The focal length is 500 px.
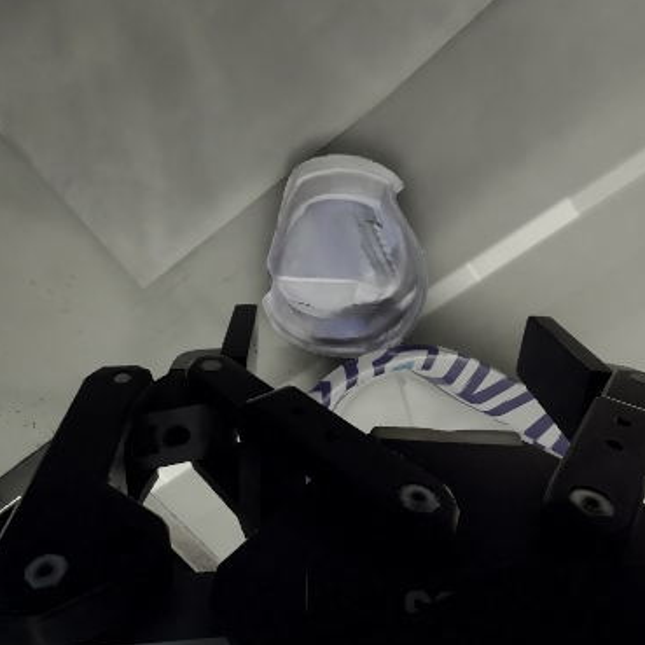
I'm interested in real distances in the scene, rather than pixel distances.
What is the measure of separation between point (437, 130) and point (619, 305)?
118 mm

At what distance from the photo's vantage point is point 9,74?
0.664 ft

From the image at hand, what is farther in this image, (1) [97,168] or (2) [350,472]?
(1) [97,168]

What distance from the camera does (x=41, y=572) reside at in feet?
0.213

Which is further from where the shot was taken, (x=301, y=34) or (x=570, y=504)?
(x=301, y=34)

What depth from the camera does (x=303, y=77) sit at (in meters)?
0.202

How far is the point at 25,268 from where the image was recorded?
24.1 centimetres

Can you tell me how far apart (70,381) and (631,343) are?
0.282 m

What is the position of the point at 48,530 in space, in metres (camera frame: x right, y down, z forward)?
(-0.038, 0.029, 0.071)

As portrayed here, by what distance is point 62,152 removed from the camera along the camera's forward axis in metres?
0.217

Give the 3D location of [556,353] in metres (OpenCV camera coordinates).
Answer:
(0.065, 0.008, 0.144)

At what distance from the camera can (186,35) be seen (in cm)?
19.6

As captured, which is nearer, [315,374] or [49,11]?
[49,11]

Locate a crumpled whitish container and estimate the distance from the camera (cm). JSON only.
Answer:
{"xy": [346, 191], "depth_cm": 21.6}

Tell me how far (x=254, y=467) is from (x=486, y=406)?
148 millimetres

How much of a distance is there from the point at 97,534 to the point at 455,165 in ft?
0.641

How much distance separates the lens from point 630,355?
248 millimetres

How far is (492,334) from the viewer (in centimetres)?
24.6
